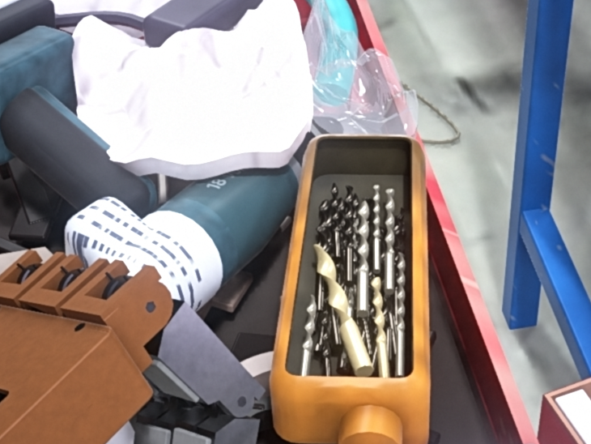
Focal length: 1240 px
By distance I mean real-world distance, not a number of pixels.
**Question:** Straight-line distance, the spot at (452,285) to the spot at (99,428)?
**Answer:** 15.1 in

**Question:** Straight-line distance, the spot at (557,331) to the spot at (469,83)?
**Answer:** 23.4 in

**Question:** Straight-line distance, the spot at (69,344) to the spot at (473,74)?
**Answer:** 67.7 in

